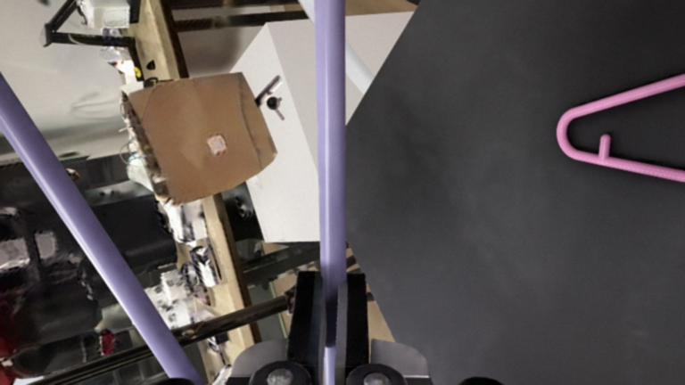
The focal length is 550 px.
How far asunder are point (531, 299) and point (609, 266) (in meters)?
0.09

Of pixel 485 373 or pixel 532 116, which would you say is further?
pixel 485 373

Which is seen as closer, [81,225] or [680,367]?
[81,225]

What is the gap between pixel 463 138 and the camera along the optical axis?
1.647 ft

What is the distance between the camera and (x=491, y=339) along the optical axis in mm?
532

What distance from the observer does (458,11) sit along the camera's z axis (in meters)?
0.47

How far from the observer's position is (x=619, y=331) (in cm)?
40.8

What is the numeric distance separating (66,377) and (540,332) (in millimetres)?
526

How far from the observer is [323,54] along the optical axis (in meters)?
0.12

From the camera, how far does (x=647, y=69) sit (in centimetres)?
34.8

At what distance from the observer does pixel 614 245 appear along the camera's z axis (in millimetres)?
396

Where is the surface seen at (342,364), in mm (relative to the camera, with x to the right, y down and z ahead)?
(0, 36, 114)

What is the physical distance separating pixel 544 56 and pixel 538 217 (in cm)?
12.9

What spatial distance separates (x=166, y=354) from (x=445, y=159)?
16.26 inches

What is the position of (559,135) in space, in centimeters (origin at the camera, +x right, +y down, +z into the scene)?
(16.1, -4.2, 40.5)

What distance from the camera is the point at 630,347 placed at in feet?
1.32

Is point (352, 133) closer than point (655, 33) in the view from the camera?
No
